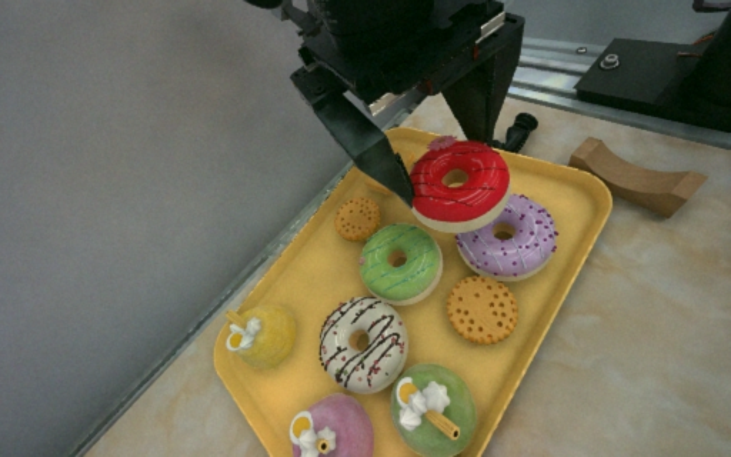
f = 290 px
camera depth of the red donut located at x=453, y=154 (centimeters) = 19.3
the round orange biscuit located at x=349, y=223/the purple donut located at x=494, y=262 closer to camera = purple donut
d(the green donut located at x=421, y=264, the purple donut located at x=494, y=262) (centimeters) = 5.1
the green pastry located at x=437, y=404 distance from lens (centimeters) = 16.1
